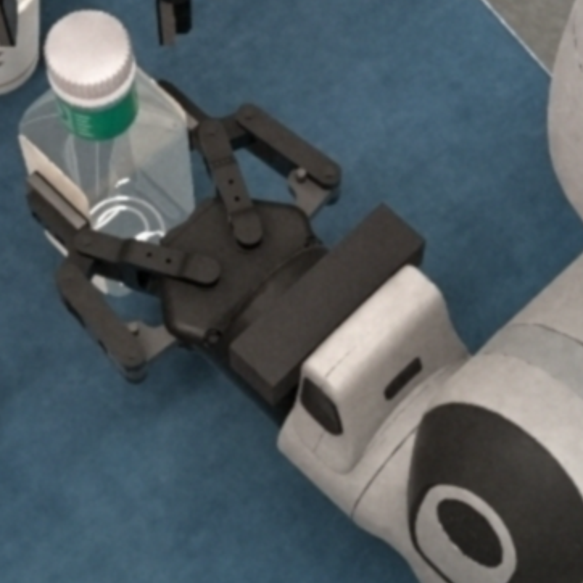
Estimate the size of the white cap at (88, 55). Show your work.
Actual span ≈ 3.8 cm
Edges: (80, 11), (97, 97)
Apparent span = sqrt((97 - 80)^2 + (97 - 11)^2) = 88 px
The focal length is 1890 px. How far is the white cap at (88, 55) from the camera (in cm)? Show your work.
Distance = focal length * actual span / apparent span = 1890 * 3.8 / 88 = 81.6 cm
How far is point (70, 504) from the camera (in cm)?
91.5
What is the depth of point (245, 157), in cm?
99.6
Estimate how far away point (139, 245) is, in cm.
84.8
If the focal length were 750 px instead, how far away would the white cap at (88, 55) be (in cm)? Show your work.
Distance = focal length * actual span / apparent span = 750 * 3.8 / 88 = 32.4 cm
